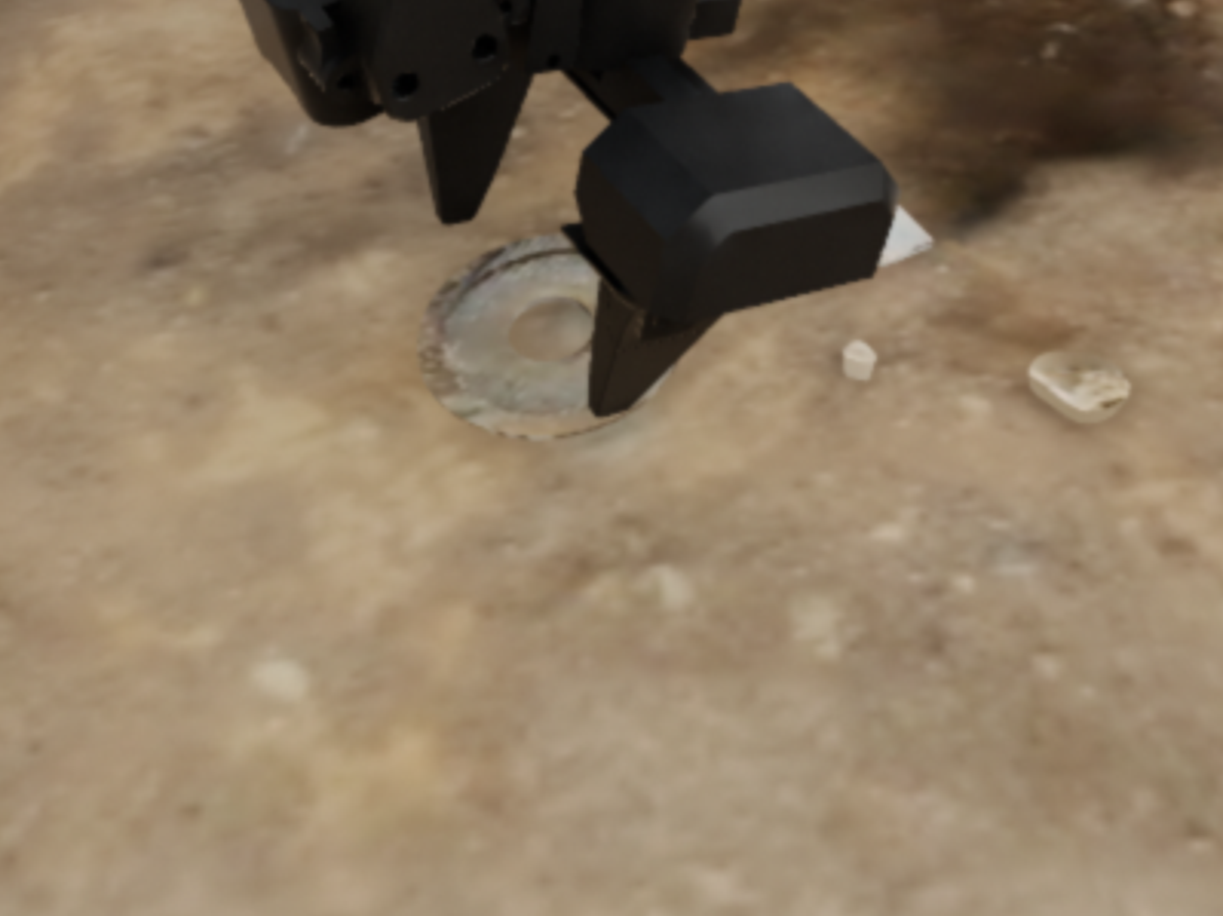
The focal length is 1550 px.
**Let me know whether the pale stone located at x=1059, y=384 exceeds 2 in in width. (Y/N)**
N

